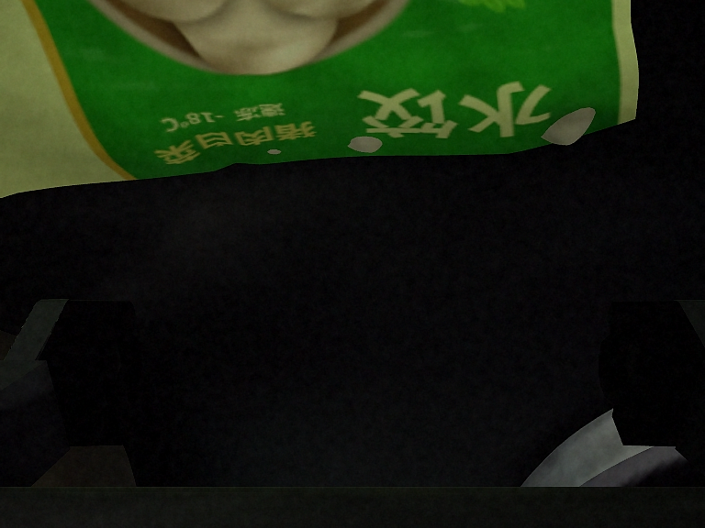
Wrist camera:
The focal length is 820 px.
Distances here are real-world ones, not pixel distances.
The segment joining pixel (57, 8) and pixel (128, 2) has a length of 19 millimeters.
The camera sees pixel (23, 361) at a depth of 117 millimeters.
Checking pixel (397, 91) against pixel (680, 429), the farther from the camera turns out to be pixel (397, 91).
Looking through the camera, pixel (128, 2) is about 222 millimeters away.
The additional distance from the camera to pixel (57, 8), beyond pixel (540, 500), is 136 millimeters.
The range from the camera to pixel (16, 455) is 118 millimeters.
